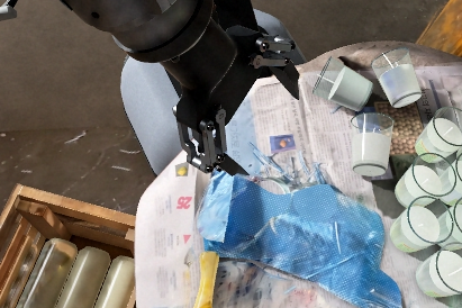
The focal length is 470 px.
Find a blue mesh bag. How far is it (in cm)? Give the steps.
Location: (291, 217)
Edge pixels: (204, 193), (380, 261)
Span in the image = sqrt((380 - 204)**2 + (261 - 193)**2) = 189 px
Actual span ~ 28.0 cm
Distance = focal length * actual span / span in the image = 470 * 28.0 / 189 = 69.6 cm
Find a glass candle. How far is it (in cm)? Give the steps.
Location: (364, 156)
Edge pixels: (372, 112), (372, 176)
Span in the image = 176 - 112 = 64 px
Actual span ~ 10.1 cm
Distance = focal length * actual span / span in the image = 470 * 10.1 / 64 = 74.2 cm
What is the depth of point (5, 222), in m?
1.017
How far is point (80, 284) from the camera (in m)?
1.154
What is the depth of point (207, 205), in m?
0.672
